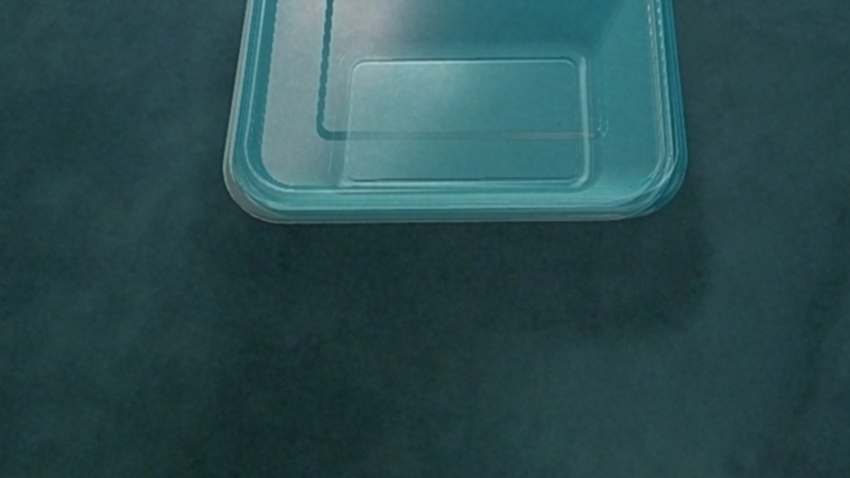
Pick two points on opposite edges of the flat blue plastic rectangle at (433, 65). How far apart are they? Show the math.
True size ≈ 14.0 cm
Edges: (245, 65), (678, 65)
Size in pixels = 678 − 245 = 433 px
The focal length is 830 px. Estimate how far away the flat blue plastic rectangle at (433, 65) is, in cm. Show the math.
Depth = focal length × true size ÷ size in pixels = 830 × 14.0 ÷ 433 = 26.8 cm
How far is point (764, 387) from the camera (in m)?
0.28
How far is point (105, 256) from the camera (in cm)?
30.5
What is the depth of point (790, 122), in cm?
32.0
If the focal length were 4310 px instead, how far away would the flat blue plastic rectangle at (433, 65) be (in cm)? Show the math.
Depth = focal length × true size ÷ size in pixels = 4310 × 14.0 ÷ 433 = 139.4 cm
